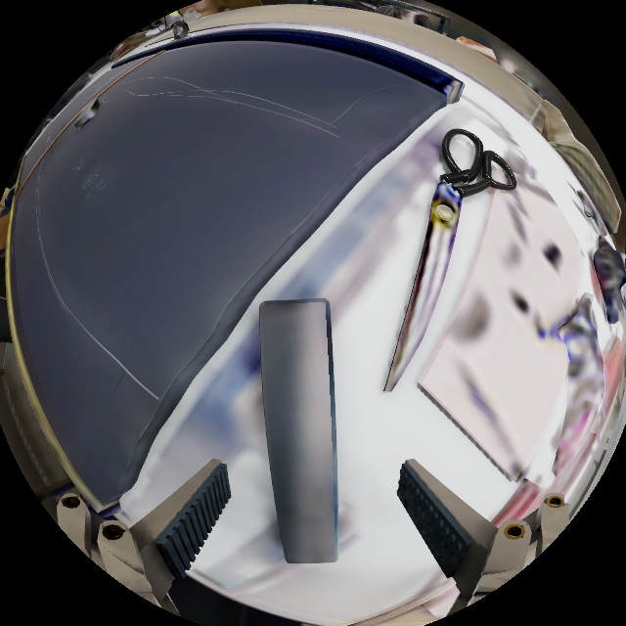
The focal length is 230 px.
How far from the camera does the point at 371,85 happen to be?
0.181 m

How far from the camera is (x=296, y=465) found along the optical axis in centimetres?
11.4

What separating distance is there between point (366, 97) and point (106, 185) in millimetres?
318

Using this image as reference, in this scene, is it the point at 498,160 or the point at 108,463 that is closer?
the point at 108,463

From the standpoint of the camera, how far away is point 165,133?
0.547 ft

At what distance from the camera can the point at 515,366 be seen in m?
0.142

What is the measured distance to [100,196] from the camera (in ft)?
0.509

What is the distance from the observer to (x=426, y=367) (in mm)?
149

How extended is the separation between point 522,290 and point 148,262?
328 millimetres

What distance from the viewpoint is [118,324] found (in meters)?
0.134

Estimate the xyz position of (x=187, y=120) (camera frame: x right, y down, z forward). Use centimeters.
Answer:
(-14.5, -22.2, 16.9)

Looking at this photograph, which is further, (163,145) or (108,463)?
(163,145)

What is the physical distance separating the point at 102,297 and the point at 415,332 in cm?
25.4

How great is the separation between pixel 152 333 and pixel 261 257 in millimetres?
95

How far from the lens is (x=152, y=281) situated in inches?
5.49

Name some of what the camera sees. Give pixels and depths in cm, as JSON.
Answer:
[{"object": "grey metal weight", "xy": [294, 328], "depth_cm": 12.6}, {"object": "pale pink sheet", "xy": [504, 382], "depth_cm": 14.0}, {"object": "black handled scissors", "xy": [444, 198], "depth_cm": 16.3}]

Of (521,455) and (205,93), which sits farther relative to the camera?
(205,93)

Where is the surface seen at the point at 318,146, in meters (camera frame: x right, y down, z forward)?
(0.005, -0.141, 0.158)
